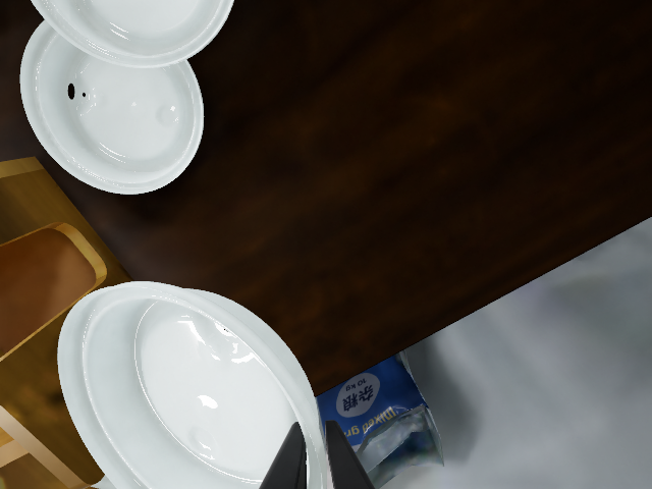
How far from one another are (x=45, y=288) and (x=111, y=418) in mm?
157

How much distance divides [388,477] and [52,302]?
1.042 metres

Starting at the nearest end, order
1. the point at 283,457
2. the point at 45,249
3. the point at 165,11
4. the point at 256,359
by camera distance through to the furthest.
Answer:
1. the point at 283,457
2. the point at 256,359
3. the point at 165,11
4. the point at 45,249

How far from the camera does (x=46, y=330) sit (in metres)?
0.169

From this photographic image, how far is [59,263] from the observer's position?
0.228 m

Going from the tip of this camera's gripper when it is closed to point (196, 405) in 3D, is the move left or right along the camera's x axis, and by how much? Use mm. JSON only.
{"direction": "left", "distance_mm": 40}

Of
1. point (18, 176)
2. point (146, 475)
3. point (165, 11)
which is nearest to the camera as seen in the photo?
point (146, 475)

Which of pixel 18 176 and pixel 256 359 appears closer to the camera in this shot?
pixel 256 359

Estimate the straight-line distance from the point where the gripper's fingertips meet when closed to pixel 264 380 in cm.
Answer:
2.1

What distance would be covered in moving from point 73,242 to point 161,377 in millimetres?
144

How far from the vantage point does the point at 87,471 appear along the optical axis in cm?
15.7

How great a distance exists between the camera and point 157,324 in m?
0.115

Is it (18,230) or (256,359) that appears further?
(18,230)

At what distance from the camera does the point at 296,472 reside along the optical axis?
7.1cm

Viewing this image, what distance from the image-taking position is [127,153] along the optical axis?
20.7 cm

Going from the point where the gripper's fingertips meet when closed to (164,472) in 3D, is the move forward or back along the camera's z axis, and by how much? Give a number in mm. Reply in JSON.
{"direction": "forward", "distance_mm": 28}

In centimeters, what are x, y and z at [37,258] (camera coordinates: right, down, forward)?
(-18.1, 0.9, 22.7)

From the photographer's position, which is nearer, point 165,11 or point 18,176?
point 165,11

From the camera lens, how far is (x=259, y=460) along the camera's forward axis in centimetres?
11.5

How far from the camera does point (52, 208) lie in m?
0.205

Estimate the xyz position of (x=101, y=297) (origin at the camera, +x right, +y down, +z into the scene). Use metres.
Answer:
(-0.065, 0.015, 0.104)

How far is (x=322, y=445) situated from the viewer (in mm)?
86

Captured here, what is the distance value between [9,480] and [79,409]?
0.174 meters

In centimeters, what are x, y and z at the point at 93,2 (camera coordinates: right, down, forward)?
(-10.6, -11.0, 16.5)

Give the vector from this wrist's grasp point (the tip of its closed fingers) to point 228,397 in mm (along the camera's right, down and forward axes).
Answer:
(-27, -6, 13)

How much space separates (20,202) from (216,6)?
0.141 meters

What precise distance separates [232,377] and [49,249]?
18.8 centimetres
